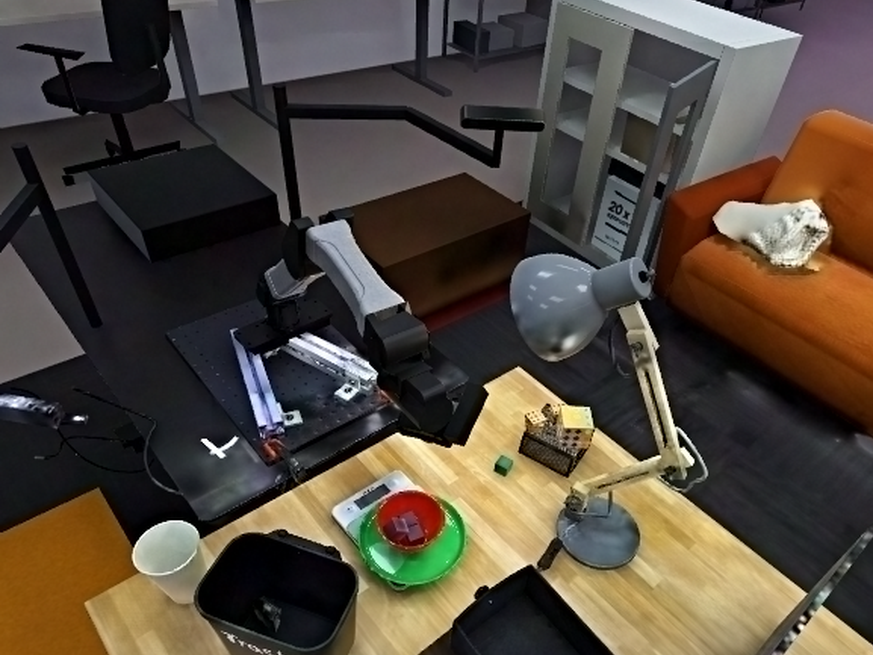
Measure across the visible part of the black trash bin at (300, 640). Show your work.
Physical size ~ 21.0 cm
Edge pixels: (204, 574), (355, 631)
Apparent size = sqrt((355 - 204)**2 + (631 - 574)**2) = 161 px
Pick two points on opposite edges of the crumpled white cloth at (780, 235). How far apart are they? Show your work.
Physical size ~ 40.9 cm
Edge pixels: (726, 235), (828, 235)
Apparent size = 828 - 726 = 102 px
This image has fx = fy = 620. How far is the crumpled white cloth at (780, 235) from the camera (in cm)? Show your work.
Distance = focal length * physical size / apparent size = 620 * 40.9 / 102 = 248.6 cm
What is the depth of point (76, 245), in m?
1.556
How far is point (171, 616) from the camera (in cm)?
92.6
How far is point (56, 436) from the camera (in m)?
2.035
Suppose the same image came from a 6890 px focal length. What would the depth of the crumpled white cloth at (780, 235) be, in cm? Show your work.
Distance = focal length * physical size / apparent size = 6890 * 40.9 / 102 = 2762.8 cm
